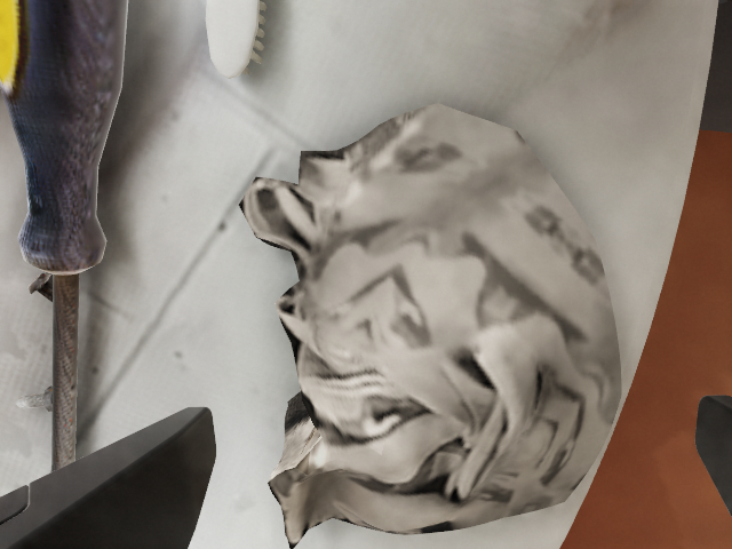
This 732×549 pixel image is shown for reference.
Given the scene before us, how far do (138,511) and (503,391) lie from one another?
6.9 cm

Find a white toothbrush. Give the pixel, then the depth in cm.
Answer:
(225, 46), 13.2 cm

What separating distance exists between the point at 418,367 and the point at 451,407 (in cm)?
1.1

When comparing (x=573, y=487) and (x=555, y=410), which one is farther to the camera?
(x=573, y=487)

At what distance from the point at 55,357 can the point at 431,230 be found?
10.7 cm

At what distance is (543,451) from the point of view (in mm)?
127

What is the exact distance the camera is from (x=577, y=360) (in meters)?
0.125

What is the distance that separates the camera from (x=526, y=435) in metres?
0.122

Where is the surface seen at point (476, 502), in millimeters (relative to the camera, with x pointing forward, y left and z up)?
(142, -27, -55)

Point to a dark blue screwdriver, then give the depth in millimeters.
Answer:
(42, 48), 122 millimeters

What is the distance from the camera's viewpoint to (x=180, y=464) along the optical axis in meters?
0.092

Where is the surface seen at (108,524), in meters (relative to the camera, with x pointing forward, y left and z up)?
(0.074, 0.032, -0.031)

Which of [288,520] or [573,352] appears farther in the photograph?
[288,520]

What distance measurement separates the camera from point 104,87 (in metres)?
0.132

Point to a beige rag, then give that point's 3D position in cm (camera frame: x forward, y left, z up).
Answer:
[452,245], at (12.8, -1.9, 0.6)

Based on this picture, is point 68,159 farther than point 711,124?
No

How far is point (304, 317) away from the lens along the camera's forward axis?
148 mm

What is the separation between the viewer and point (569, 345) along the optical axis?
12.4 centimetres

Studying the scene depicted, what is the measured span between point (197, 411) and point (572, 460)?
3.35 inches

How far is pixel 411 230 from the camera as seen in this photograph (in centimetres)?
13.3
